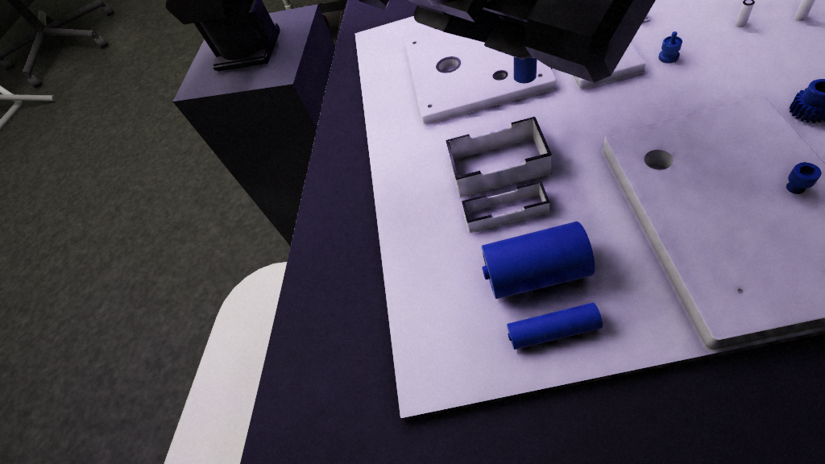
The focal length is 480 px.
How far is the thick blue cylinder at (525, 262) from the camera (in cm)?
26.8
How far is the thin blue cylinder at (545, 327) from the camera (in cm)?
25.8
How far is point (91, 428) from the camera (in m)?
1.285
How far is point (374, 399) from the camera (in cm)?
28.1
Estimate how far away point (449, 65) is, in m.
0.424
